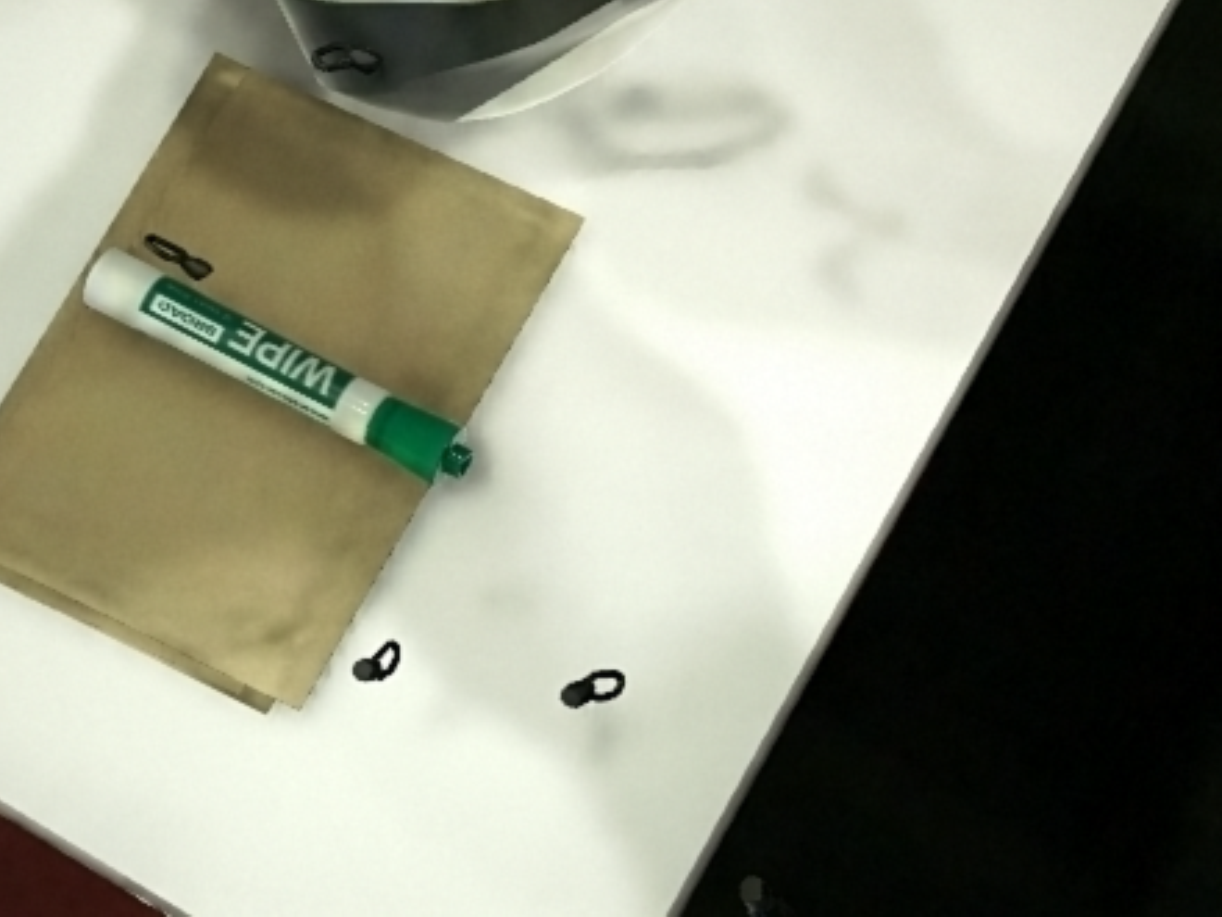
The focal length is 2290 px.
Can u tell how long the marker located at (304,387) is
In meters, please.
About 0.091 m.
For a 0.036 m opening, is the marker located at (304,387) narrow enough? True or false?
True.
What distance is the marker located at (304,387) from the camera at in meters?
About 0.631 m.
Tell me how far into the scene the brown paper located at (190,118) sits, measured from the camera. In meters, please.
About 0.687 m.
